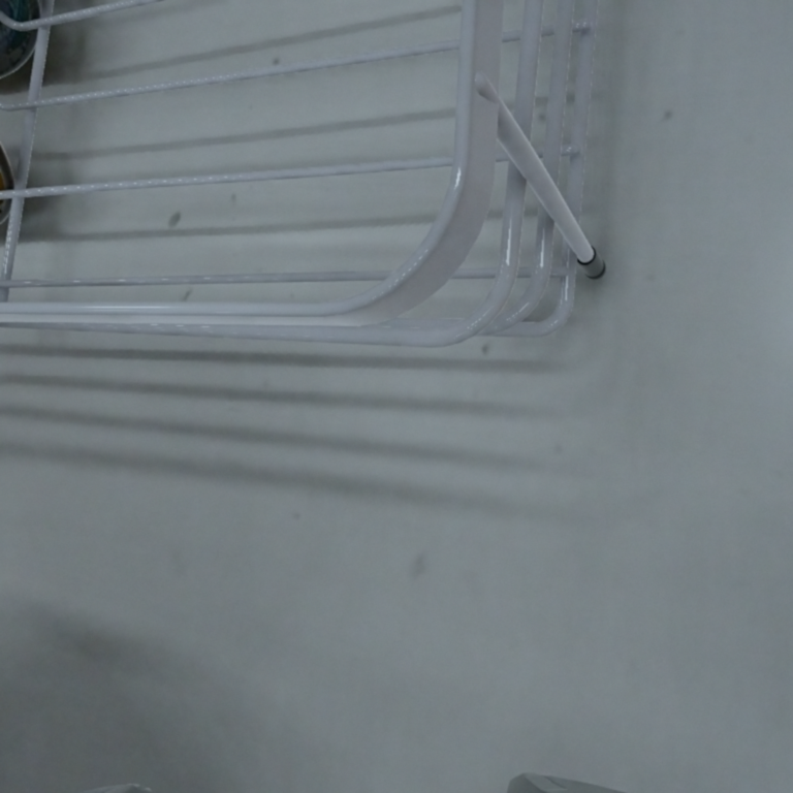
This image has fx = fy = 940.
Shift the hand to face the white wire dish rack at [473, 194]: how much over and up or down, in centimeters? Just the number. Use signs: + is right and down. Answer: 1.6, -4.3
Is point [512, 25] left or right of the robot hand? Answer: right
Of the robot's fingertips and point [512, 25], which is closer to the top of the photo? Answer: point [512, 25]
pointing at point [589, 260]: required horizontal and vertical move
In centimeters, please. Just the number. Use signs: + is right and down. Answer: 5.1, -1.1
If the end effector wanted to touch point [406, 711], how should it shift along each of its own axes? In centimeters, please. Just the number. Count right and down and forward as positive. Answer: 0.8, 10.5, 12.3
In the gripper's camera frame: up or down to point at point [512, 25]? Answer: up
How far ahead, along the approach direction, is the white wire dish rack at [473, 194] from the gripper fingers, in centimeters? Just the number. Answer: 5.4
